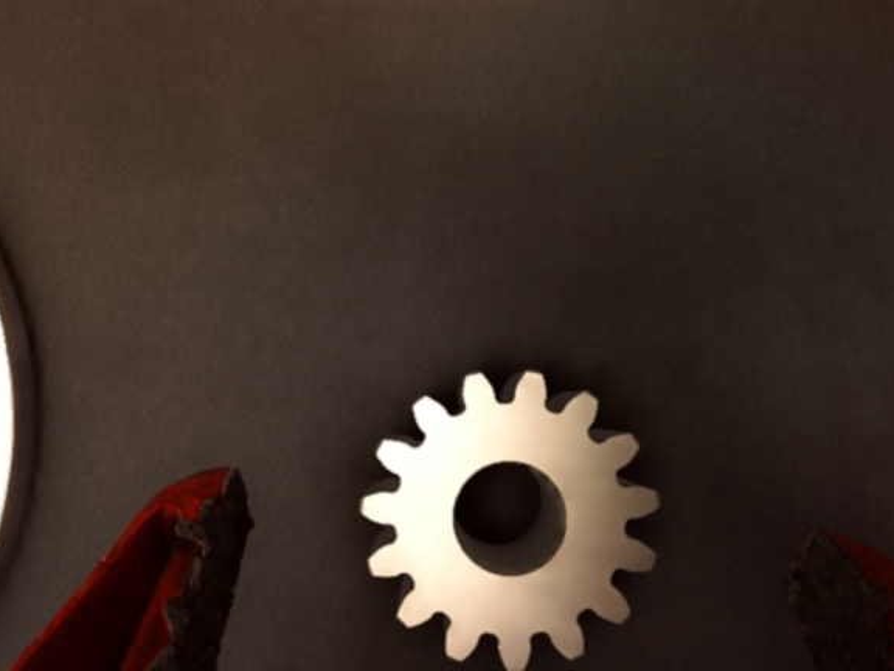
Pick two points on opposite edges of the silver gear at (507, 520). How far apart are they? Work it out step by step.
Actual span ≈ 4.2 cm
Edges: (385, 527), (651, 512)
Span in pixels = √((651 − 385)² + (527 − 512)²) = 266 px
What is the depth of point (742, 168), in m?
0.146
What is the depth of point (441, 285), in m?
0.147
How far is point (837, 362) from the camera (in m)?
0.143
